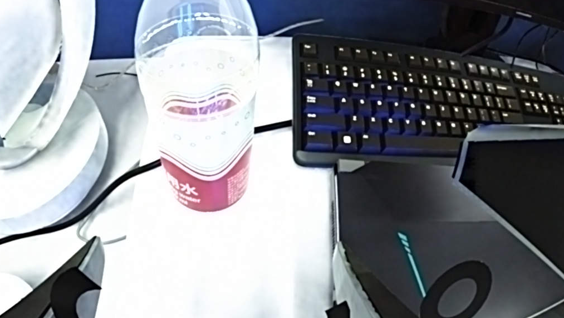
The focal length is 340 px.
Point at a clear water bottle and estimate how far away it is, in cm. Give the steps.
Location: (205, 109)
Edges: (142, 91), (257, 82)
Size in the image = √((257 − 142)² + (91 − 82)²) = 115 px
True size ≈ 5.8 cm
Distance = focal length × true size ÷ size in the image = 340 × 5.8 ÷ 115 = 17.1 cm
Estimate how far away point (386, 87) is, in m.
0.32
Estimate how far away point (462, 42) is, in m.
0.38
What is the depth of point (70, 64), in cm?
26.8
